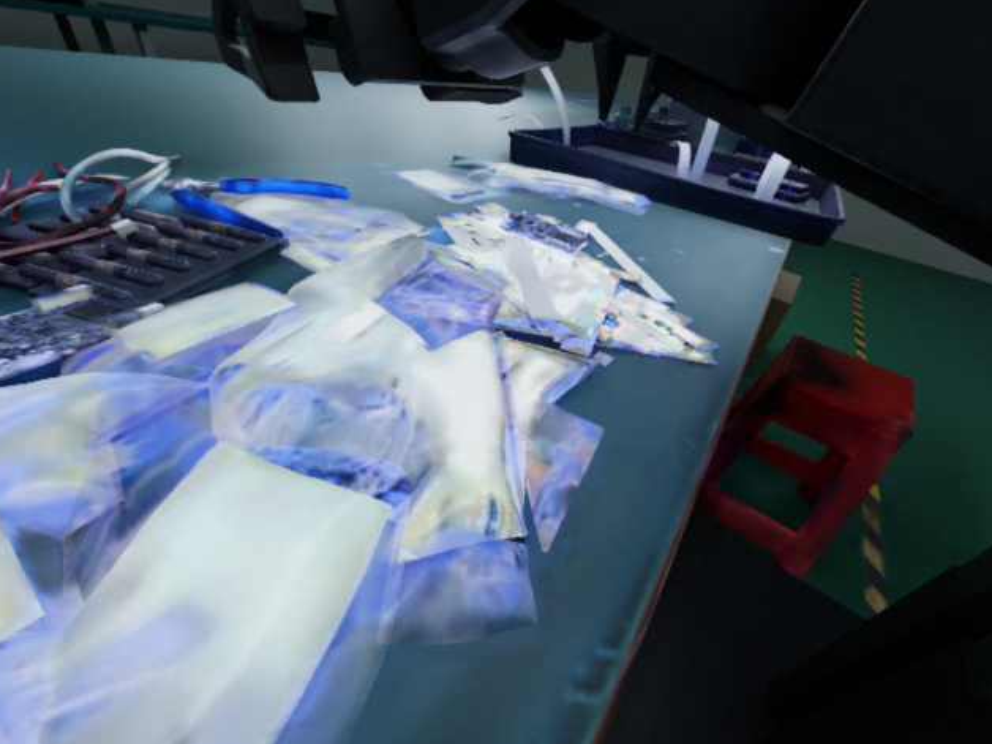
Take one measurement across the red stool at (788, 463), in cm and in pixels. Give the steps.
Actual size: about 51.0 cm
Endpoints: (737, 532), (867, 361)
Size in pixels = sqrt((867 - 737)^2 + (532 - 361)^2) = 215 px
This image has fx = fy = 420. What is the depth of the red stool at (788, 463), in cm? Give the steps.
Distance from the camera = focal length * actual size / size in pixels = 420 * 51.0 / 215 = 99.6 cm
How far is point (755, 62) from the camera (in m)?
0.109
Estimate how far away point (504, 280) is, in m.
0.230
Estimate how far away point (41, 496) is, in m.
0.102
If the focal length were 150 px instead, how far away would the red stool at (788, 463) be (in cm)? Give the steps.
Distance from the camera = focal length * actual size / size in pixels = 150 * 51.0 / 215 = 35.6 cm
